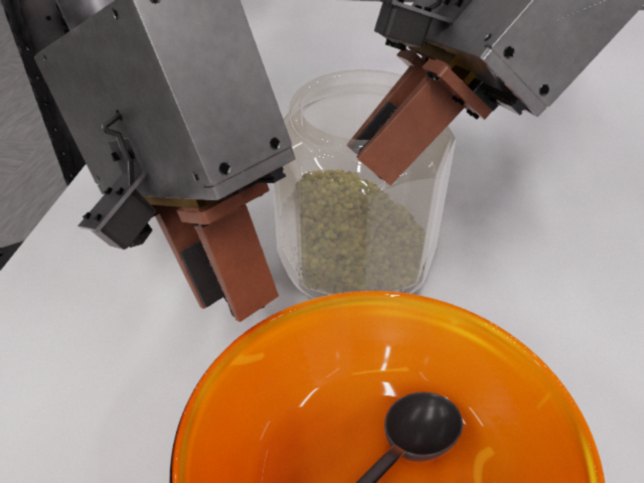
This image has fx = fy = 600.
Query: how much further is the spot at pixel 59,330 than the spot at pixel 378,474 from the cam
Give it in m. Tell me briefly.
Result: My estimate is 0.135 metres.
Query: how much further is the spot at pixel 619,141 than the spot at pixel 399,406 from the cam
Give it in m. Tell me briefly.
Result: My estimate is 0.262 metres.
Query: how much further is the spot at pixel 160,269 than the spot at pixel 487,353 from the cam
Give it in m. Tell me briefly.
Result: My estimate is 0.135 metres.
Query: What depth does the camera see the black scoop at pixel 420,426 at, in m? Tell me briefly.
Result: The camera is 0.348 metres from the black scoop at pixel 420,426.
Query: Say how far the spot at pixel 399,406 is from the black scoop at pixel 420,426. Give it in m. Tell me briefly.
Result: Straight line: 0.017 metres.
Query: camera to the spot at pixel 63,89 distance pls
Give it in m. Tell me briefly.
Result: 0.313 metres.
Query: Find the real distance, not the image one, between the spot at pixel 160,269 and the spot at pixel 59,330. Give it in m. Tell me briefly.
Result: Around 0.087 metres, point to point.
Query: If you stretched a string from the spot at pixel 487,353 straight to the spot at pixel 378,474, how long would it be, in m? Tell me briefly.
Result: About 0.096 metres apart.
